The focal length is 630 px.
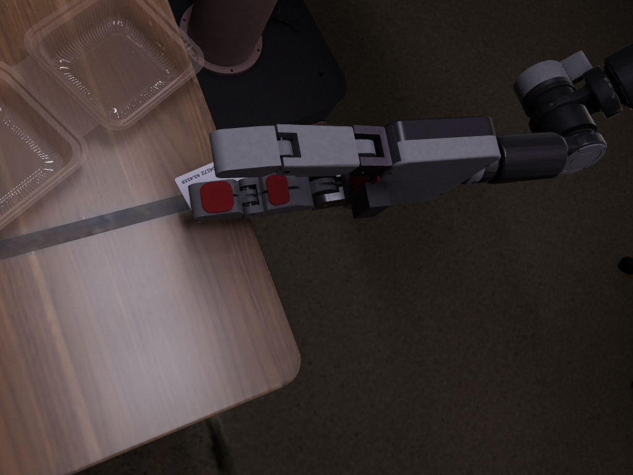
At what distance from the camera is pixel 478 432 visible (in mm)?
1690

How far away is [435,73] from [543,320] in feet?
2.663

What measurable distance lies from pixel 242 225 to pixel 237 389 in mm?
174

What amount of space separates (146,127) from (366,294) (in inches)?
42.69

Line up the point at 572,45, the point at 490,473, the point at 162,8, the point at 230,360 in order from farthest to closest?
the point at 572,45 > the point at 490,473 > the point at 162,8 > the point at 230,360

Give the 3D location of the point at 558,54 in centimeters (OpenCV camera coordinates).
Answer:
(82.7, -62.7, 215.1)

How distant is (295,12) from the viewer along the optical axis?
5.036ft

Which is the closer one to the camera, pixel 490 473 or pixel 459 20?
pixel 490 473

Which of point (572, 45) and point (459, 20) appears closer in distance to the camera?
point (459, 20)

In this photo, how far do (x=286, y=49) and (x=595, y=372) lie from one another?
4.241ft

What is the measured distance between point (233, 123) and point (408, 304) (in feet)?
2.262

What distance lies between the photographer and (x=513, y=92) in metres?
2.037

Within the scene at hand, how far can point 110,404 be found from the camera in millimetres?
598

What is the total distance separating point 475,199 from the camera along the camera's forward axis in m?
1.879

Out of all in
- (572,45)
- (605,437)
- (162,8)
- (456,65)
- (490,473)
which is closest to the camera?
(162,8)

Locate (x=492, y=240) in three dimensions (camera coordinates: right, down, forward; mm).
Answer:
(521, 8, 1863)

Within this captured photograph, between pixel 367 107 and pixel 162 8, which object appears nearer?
pixel 162 8

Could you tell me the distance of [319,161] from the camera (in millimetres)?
516

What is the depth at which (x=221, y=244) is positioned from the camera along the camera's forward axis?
67.4 cm

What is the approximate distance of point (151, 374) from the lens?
61.6 centimetres

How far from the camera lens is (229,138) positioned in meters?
0.492

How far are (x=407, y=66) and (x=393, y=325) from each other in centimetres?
79.3

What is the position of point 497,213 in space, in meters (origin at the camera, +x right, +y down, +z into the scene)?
(0.546, -0.072, 1.894)
